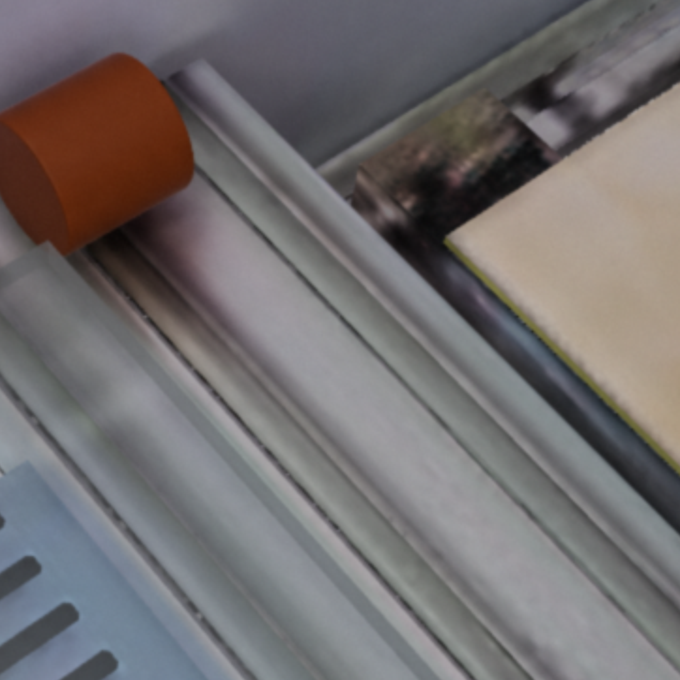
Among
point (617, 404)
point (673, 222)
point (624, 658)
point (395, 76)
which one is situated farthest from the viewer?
point (395, 76)

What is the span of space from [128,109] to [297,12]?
0.261 ft

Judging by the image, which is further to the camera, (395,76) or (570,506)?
(395,76)

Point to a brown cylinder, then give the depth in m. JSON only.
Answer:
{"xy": [104, 175], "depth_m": 0.356}

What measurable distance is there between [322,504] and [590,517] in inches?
1.96

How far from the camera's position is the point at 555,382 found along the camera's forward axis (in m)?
0.385

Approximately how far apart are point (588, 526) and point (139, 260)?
9.9 cm

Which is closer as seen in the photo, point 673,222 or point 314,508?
point 314,508

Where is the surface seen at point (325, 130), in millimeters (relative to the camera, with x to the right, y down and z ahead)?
(-3, -51, 478)

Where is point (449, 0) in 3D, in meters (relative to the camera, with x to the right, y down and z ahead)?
(0.027, -0.082, 0.473)

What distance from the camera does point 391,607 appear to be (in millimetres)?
345

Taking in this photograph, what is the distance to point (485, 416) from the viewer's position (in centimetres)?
36.7

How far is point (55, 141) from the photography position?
1.156ft

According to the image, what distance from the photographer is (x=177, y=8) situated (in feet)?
1.286

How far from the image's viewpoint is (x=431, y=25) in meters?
0.476

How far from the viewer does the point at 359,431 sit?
364 millimetres

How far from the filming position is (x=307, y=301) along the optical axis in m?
0.378

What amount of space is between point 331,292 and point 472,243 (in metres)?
0.032
